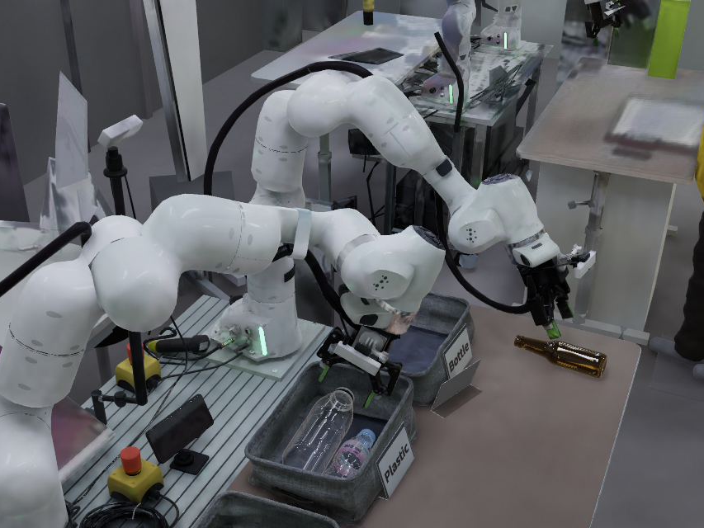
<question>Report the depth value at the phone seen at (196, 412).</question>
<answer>Depth: 1.83 metres.</answer>
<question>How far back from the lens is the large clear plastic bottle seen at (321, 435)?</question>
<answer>Around 1.57 metres.</answer>
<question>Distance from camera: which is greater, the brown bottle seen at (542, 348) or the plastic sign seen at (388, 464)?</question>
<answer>Looks like the brown bottle.</answer>
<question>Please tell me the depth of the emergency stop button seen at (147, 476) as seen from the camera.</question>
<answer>Estimated at 1.72 metres.</answer>
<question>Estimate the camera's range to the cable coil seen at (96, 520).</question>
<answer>Approximately 1.66 metres.</answer>
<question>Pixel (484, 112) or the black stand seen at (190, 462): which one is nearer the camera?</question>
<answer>The nearer one is the black stand seen at (190, 462).</answer>
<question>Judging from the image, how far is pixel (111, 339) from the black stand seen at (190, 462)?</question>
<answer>0.83 metres or so.</answer>
